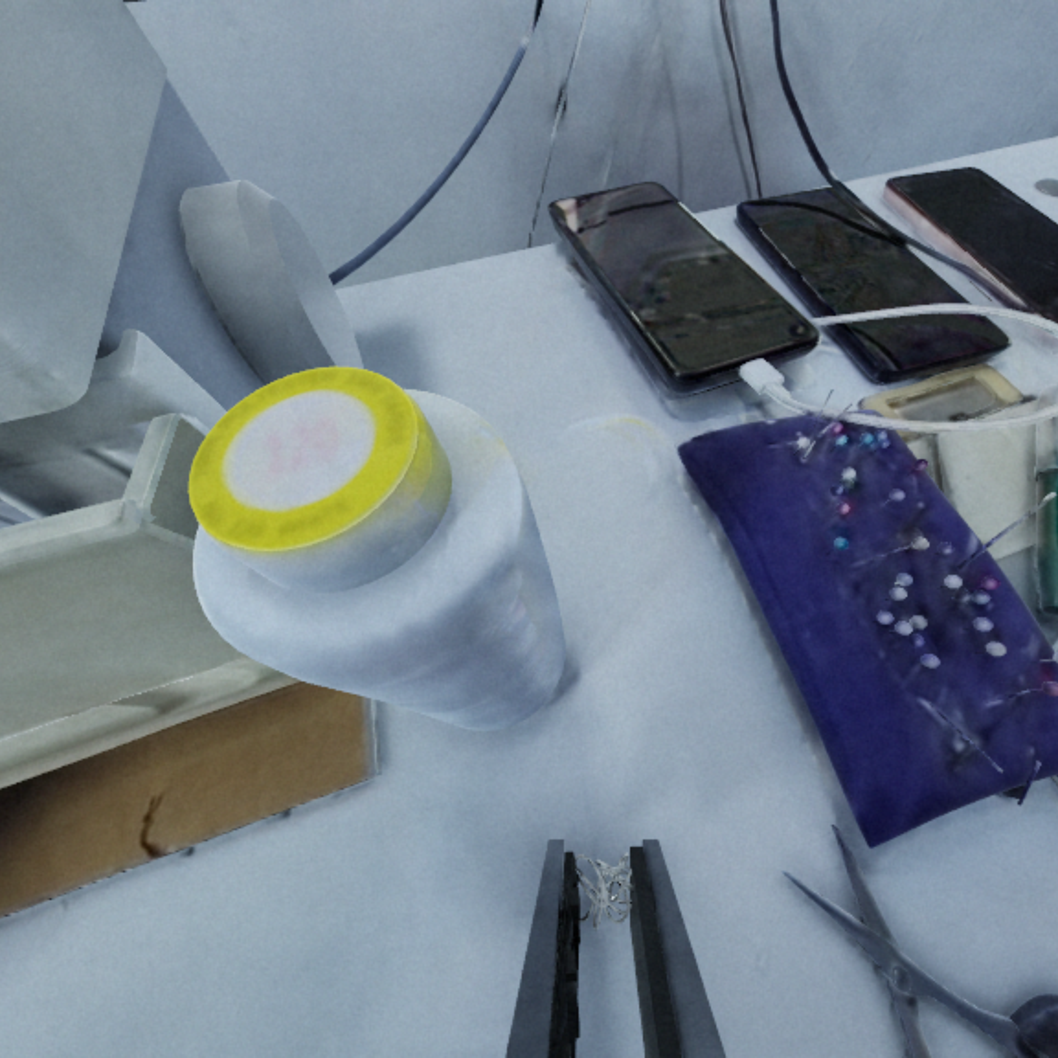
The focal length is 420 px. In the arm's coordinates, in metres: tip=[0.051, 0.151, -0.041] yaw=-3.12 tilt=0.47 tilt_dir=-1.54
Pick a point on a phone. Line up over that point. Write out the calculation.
Phone: pixel (1049, 278)
Going straight down, the gripper lands at: (600, 859)
Offset right in the image ~ 0.251 m
Offset up in the image ~ 0.260 m
Image right, in the arm's axes = (cos(yaw), sin(yaw)) = (cos(-3.12), sin(-3.12)) = (-1.000, -0.022)
Image up, in the arm's axes = (-sin(yaw), cos(yaw)) = (0.022, -1.000)
Move = offset right * image right + offset up * image up = 0.251 * (-1.000, -0.022) + 0.260 * (0.022, -1.000) = (-0.245, -0.266) m
Target = tip + move = (0.051, 0.151) + (-0.245, -0.266) = (-0.194, -0.115) m
Distance to move = sqrt((-0.245)**2 + (-0.266)**2) = 0.362 m
Already lined up (within 0.02 m)? 0.362 >= 0.02, so no
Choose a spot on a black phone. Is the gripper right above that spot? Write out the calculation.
Black phone: pixel (713, 313)
Going straight down, the gripper lands at: (600, 859)
Offset right in the image ~ 0.057 m
Offset up in the image ~ 0.216 m
Image right, in the arm's axes = (cos(yaw), sin(yaw)) = (cos(-3.12), sin(-3.12)) = (-1.000, -0.022)
Image up, in the arm's axes = (-sin(yaw), cos(yaw)) = (0.022, -1.000)
Move = offset right * image right + offset up * image up = 0.057 * (-1.000, -0.022) + 0.216 * (0.022, -1.000) = (-0.052, -0.217) m
Target = tip + move = (0.051, 0.151) + (-0.052, -0.217) = (-0.001, -0.066) m
Distance to move = sqrt((-0.052)**2 + (-0.217)**2) = 0.223 m
Lined up (within 0.02 m)? 0.223 >= 0.02, so no
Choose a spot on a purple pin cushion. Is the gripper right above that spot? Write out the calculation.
Purple pin cushion: pixel (882, 557)
Going straight down, the gripper lands at: (600, 859)
Offset right in the image ~ 0.084 m
Offset up in the image ~ 0.079 m
Image right, in the arm's axes = (cos(yaw), sin(yaw)) = (cos(-3.12), sin(-3.12)) = (-1.000, -0.022)
Image up, in the arm's axes = (-sin(yaw), cos(yaw)) = (0.022, -1.000)
Move = offset right * image right + offset up * image up = 0.084 * (-1.000, -0.022) + 0.079 * (0.022, -1.000) = (-0.082, -0.081) m
Target = tip + move = (0.051, 0.151) + (-0.082, -0.081) = (-0.031, 0.070) m
Distance to move = sqrt((-0.082)**2 + (-0.081)**2) = 0.115 m
Lined up (within 0.02 m)? 0.115 >= 0.02, so no
